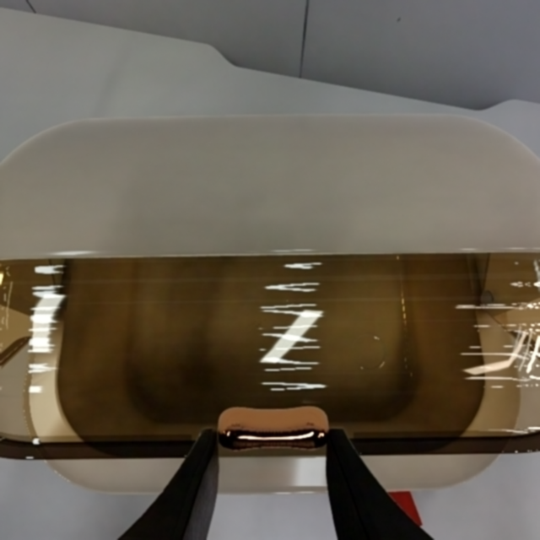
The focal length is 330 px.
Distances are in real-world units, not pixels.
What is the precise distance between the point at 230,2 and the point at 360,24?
163 mm

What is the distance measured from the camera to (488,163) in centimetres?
14.5

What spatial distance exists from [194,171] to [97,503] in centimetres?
36.6

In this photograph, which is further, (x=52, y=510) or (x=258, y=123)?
(x=52, y=510)

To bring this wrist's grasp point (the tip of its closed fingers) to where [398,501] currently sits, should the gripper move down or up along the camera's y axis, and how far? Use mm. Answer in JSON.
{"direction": "down", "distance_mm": 130}

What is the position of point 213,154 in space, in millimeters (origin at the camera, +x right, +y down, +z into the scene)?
(-25, -50, 147)

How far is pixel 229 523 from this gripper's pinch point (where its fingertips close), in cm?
26.8

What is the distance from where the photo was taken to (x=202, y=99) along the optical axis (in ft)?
1.50

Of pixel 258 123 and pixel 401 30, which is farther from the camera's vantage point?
pixel 401 30

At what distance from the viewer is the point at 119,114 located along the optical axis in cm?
45.1

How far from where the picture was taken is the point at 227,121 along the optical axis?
171 mm

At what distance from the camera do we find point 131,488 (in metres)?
0.22

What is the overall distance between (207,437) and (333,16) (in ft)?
1.56

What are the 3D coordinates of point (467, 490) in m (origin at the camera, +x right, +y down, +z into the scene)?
(0.199, 0.222, 0.338)

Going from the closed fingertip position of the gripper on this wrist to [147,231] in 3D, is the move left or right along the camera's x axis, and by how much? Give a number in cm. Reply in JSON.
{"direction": "left", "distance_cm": 4.9}

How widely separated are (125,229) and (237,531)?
1.111 ft

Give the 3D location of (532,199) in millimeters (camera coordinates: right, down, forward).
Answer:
(108, -29, 137)

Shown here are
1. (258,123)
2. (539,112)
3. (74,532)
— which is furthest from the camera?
(539,112)

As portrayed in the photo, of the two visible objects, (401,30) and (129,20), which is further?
(129,20)

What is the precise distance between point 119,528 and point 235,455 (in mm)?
189

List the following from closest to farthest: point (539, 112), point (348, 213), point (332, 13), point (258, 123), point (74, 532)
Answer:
point (348, 213) < point (258, 123) < point (74, 532) < point (332, 13) < point (539, 112)

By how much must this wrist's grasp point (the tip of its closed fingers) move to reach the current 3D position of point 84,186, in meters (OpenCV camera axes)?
(-0.078, -0.107, 0.004)

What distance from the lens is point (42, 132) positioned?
0.17 meters

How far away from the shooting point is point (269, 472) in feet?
0.72

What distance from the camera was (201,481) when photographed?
0.346ft

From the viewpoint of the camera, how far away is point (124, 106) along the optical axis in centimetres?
45.4

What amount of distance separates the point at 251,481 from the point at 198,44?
0.54 meters
